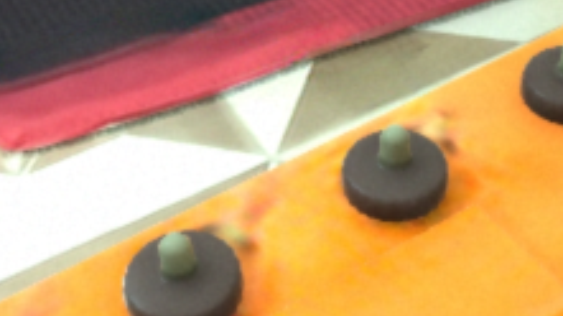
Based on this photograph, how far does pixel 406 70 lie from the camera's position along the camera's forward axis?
95.1 cm

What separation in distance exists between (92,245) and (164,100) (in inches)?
6.87

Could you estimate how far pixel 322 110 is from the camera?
3.008 feet

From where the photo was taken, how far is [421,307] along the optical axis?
0.907 ft

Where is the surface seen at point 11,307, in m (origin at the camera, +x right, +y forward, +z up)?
(-0.081, 0.295, -0.045)

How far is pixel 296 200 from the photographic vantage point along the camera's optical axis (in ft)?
1.04

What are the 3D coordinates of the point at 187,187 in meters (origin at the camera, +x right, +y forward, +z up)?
(-0.083, 0.858, -0.026)

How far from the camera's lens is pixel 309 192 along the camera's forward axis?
319mm

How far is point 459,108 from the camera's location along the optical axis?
34.2 cm

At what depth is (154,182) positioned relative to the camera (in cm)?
86.6

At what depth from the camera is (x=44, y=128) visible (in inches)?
35.80

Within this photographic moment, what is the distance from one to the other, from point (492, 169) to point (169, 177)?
1.890 ft

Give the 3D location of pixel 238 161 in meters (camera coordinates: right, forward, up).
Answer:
(-0.039, 0.876, -0.003)

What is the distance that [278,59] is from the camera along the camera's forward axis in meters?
0.96
